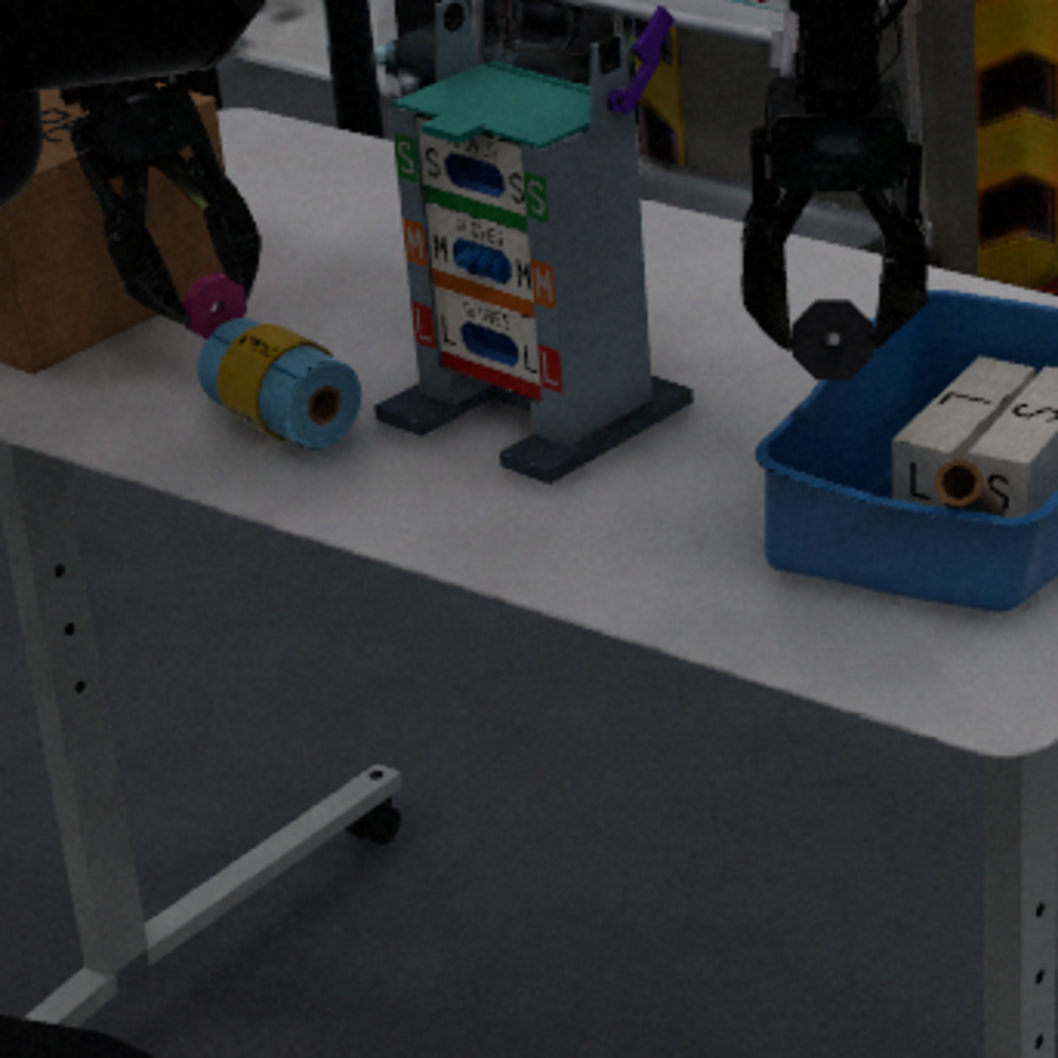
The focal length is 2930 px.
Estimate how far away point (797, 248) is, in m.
2.445
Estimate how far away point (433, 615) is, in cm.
349.1
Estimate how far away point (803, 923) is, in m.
2.932
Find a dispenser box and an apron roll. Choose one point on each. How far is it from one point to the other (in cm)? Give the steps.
Dispenser box: pixel (566, 180), depth ≈ 202.7 cm
Apron roll: pixel (331, 405), depth ≈ 213.7 cm
Gap across the image ≈ 23.7 cm
Depth gap = 213.7 - 202.7 = 11.0 cm
Distance = sqrt(gap across the image^2 + depth gap^2) = sqrt(23.7^2 + 11.0^2) = 26.1 cm
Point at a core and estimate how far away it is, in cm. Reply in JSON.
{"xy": [951, 485], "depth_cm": 188.9}
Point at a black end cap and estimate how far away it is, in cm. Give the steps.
Position in the image: (825, 356)
Edge pixels: (792, 339), (872, 339)
Apparent size = 872 - 792 = 80 px
Actual size ≈ 4.8 cm
Distance from the camera = focal length * actual size / apparent size = 2930 * 4.8 / 80 = 175.8 cm
